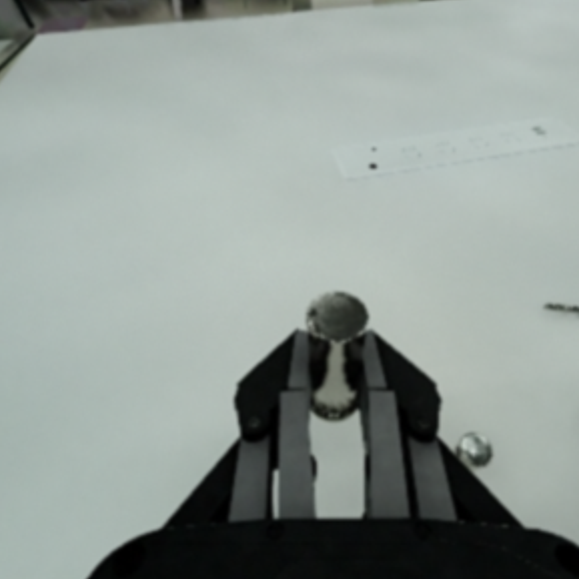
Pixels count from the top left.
to point at the white socket panel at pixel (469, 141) how must the gripper move in left right and up down
In mm, please. Right: 166mm; up: 82mm
What's the camera depth reading for the white socket panel in mm? 412mm
